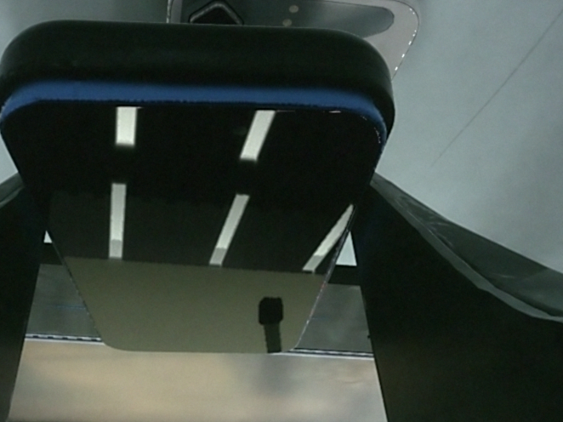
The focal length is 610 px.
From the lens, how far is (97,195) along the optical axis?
4.91 inches

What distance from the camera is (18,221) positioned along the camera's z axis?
12.3 cm

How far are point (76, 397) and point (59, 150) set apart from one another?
0.53 m

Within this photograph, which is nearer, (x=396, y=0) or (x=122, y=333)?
(x=396, y=0)

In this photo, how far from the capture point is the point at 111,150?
111 mm

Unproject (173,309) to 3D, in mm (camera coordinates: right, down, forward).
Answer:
(-33, 30, 185)

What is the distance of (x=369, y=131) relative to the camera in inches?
4.30

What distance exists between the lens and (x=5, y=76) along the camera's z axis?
0.10 m

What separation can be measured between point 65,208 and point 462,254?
82mm

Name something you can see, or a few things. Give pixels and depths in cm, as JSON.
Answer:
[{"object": "black phone case", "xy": [191, 54], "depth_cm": 10.2}]

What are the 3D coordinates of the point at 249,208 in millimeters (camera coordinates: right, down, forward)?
(-7, -1, 132)

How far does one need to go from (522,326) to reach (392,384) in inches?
2.18

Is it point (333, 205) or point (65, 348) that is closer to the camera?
point (333, 205)

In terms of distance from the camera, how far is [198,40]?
104 mm

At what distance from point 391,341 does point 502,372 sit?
45mm

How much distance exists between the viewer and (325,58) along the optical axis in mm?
105

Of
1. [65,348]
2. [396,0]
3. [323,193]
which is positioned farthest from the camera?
[65,348]

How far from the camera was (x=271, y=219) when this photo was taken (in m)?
0.14
